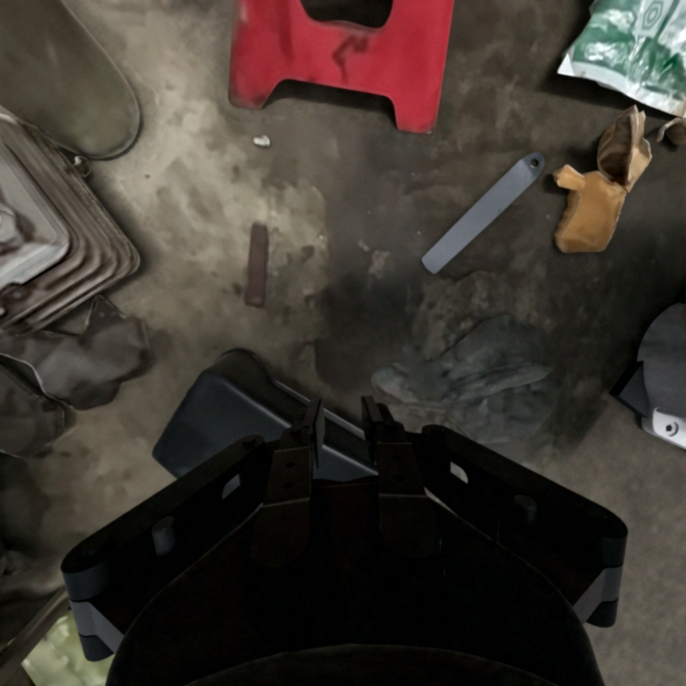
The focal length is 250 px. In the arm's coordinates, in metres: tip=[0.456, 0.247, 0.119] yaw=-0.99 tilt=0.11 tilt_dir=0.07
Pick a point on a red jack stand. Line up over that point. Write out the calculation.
Red jack stand: at (261, 39)
Going straight down, the gripper lands at: (336, 379)
Error right in the picture ≈ -0.044 m
Error up in the picture ≈ 0.284 m
Picture right, in the arm's axes = (cos(yaw), sin(yaw)) = (cos(-0.99), sin(-0.99)) = (0.549, -0.836)
Picture up, in the arm's axes = (-sin(yaw), cos(yaw)) = (0.836, 0.549)
Move = error right * picture right + error up * picture up = -0.044 * (0.549, -0.836) + 0.284 * (0.836, 0.549) = (0.213, 0.193) m
Target = tip + move = (0.456, 0.247) + (0.213, 0.193) = (0.669, 0.440) m
Distance to move = sqrt(0.213^2 + 0.193^2) = 0.287 m
Lined up already (within 0.02 m)? 0.287 >= 0.02, so no
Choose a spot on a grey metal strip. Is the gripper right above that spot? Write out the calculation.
Grey metal strip: at (487, 212)
Going straight down, the gripper lands at: (336, 379)
Error right in the picture ≈ 0.167 m
Error up in the picture ≈ 0.165 m
Picture right, in the arm's axes = (cos(yaw), sin(yaw)) = (cos(-0.99), sin(-0.99)) = (0.549, -0.836)
Picture up, in the arm's axes = (-sin(yaw), cos(yaw)) = (0.836, 0.549)
Move = error right * picture right + error up * picture up = 0.167 * (0.549, -0.836) + 0.165 * (0.836, 0.549) = (0.230, -0.049) m
Target = tip + move = (0.456, 0.247) + (0.230, -0.049) = (0.686, 0.198) m
Distance to move = sqrt(0.230^2 + (-0.049)^2) = 0.235 m
Lined up (within 0.02 m)? 0.235 >= 0.02, so no
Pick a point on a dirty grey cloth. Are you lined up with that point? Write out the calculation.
Dirty grey cloth: at (101, 368)
Going straight down, the gripper lands at: (336, 379)
Error right in the picture ≈ -0.223 m
Error up in the picture ≈ 0.028 m
Picture right, in the arm's axes = (cos(yaw), sin(yaw)) = (cos(-0.99), sin(-0.99)) = (0.549, -0.836)
Picture up, in the arm's axes = (-sin(yaw), cos(yaw)) = (0.836, 0.549)
Move = error right * picture right + error up * picture up = -0.223 * (0.549, -0.836) + 0.028 * (0.836, 0.549) = (-0.099, 0.202) m
Target = tip + move = (0.456, 0.247) + (-0.099, 0.202) = (0.357, 0.449) m
Distance to move = sqrt((-0.099)^2 + 0.202^2) = 0.225 m
Lined up (within 0.02 m)? 0.225 >= 0.02, so no
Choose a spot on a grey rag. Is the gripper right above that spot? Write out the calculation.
Grey rag: at (520, 377)
Going straight down, the gripper lands at: (336, 379)
Error right in the picture ≈ 0.186 m
Error up in the picture ≈ -0.007 m
Picture right, in the arm's axes = (cos(yaw), sin(yaw)) = (cos(-0.99), sin(-0.99)) = (0.549, -0.836)
Picture up, in the arm's axes = (-sin(yaw), cos(yaw)) = (0.836, 0.549)
Move = error right * picture right + error up * picture up = 0.186 * (0.549, -0.836) + (-0.007) * (0.836, 0.549) = (0.096, -0.159) m
Target = tip + move = (0.456, 0.247) + (0.096, -0.159) = (0.552, 0.088) m
Distance to move = sqrt(0.096^2 + (-0.159)^2) = 0.186 m
Lined up (within 0.02 m)? 0.186 >= 0.02, so no
